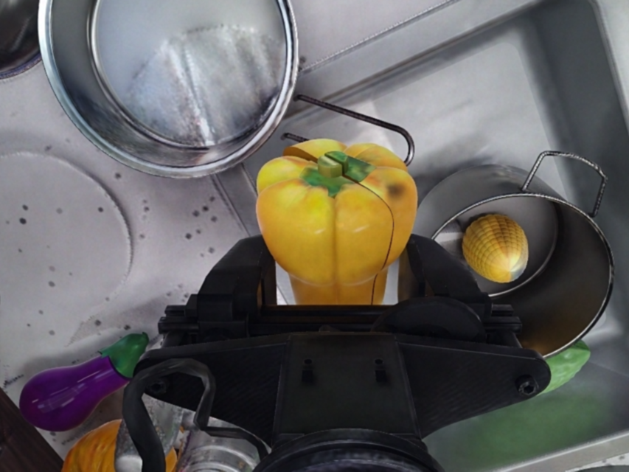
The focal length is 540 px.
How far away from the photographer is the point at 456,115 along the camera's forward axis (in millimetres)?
300

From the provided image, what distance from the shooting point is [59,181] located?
26.5 cm

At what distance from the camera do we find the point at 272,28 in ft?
0.739

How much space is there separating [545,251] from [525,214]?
28 millimetres

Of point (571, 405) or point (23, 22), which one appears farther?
point (571, 405)

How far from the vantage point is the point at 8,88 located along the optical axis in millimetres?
249

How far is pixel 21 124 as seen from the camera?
255 mm

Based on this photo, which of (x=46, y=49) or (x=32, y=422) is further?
(x=32, y=422)

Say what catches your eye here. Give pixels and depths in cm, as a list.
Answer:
- purple eggplant (51, 391): 27.9 cm
- yellow corn (491, 257): 29.0 cm

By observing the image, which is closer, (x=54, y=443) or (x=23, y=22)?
(x=23, y=22)

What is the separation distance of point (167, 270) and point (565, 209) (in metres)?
0.217

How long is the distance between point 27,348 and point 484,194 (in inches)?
10.20

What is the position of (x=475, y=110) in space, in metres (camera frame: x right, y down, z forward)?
(0.089, -0.070, 0.298)

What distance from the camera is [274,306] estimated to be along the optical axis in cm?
15.8

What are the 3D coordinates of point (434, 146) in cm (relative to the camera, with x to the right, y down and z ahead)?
(6.9, -5.1, 30.8)

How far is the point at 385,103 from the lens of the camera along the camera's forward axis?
301mm

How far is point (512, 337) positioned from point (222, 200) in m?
0.158

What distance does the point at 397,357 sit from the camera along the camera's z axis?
12.3cm
